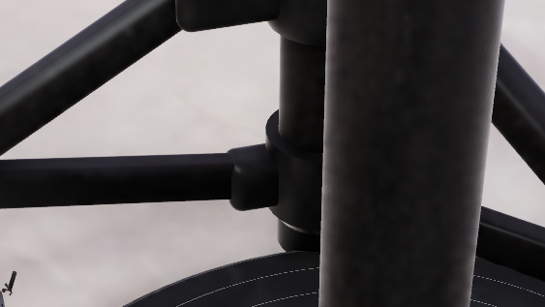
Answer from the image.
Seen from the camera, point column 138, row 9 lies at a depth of 17.5 centimetres.
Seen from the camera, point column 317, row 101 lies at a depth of 18.8 centimetres.
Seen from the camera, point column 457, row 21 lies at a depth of 11.1 centimetres.
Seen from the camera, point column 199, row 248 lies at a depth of 22.2 centimetres.
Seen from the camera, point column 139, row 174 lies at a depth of 19.0 centimetres.
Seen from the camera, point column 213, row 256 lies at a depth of 22.0 centimetres.
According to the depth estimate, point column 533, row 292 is 19.3 centimetres from the camera.
